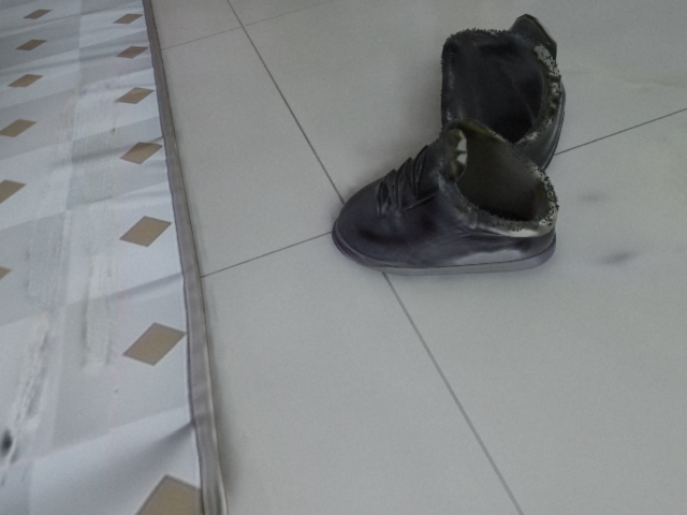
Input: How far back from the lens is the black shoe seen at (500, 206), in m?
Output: 0.580m
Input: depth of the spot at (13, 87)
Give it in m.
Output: 1.005m
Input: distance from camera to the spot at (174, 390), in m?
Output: 0.502m
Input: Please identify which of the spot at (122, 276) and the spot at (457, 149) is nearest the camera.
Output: the spot at (457, 149)
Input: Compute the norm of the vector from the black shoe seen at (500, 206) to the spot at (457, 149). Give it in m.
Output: 0.085m
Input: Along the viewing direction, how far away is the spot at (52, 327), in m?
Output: 0.583m
